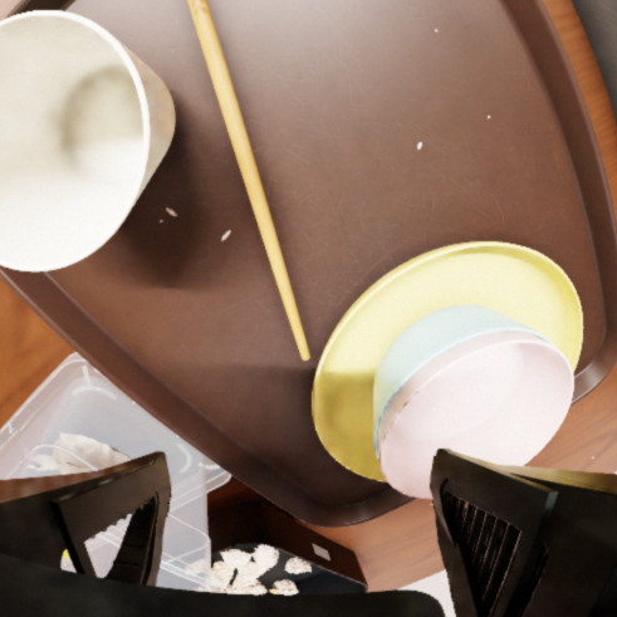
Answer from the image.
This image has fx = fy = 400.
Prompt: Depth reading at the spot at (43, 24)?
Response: It's roughly 2.9 inches from the lens.

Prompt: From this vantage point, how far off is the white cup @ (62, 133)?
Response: 5.9 inches or so.

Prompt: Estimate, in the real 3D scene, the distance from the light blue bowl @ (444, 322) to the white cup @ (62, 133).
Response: Somewhere around 8.1 inches.

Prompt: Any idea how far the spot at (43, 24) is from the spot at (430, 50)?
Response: Close to 6.2 inches.

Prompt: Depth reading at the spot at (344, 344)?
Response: Depth: 8.9 inches.

